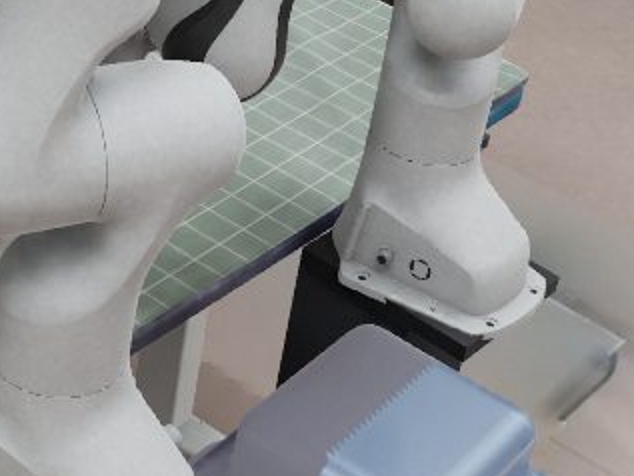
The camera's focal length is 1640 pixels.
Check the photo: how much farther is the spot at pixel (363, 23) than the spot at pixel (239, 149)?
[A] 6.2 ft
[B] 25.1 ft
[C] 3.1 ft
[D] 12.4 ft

C

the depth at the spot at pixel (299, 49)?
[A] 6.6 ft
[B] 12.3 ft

A

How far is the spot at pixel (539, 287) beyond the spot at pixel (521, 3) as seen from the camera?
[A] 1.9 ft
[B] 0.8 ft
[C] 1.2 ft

B

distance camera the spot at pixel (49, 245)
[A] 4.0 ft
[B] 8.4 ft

A

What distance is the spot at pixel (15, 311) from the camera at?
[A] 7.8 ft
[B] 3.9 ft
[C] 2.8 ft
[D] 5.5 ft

B

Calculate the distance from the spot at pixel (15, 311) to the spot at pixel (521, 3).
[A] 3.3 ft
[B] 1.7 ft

B

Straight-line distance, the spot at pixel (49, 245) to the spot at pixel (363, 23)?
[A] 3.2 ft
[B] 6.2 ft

A

